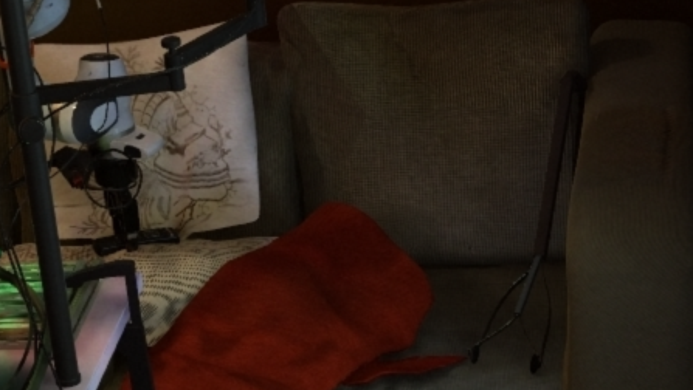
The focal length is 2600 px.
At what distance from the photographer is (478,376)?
433.4 centimetres

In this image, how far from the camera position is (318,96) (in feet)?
15.45

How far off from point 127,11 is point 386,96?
72.1cm

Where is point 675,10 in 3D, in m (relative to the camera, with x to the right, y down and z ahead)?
(0.630, -0.355, 4.997)

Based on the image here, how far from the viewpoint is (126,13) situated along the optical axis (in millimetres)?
5143

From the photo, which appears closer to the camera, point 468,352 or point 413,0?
point 468,352

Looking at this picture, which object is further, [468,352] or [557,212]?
[557,212]

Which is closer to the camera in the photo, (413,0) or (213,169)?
(213,169)

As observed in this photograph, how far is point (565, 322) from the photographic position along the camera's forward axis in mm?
4503

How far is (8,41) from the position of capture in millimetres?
3547

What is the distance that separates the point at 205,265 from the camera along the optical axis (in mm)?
4481

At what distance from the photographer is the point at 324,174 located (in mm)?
4729

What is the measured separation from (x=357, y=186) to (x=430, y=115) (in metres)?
0.19

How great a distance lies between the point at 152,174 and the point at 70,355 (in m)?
0.95

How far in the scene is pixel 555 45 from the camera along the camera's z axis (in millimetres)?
4623

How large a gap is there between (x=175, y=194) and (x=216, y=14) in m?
0.58

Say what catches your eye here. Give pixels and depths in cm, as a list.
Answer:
- reaching aid (552,174): 449.7 cm
- red blanket (340,322): 440.8 cm

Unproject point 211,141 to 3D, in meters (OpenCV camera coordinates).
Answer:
(-0.240, -0.095, 4.626)
